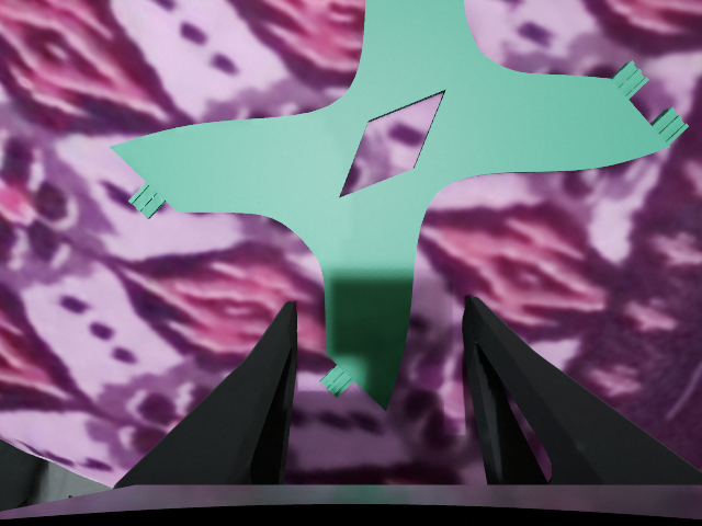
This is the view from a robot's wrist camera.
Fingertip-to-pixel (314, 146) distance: 2.3 inches.
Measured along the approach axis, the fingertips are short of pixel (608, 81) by 1.6 inches.
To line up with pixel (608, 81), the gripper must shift right.
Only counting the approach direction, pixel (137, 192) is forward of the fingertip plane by 0.9 inches.
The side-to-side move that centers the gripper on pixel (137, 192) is 3.1 inches left.
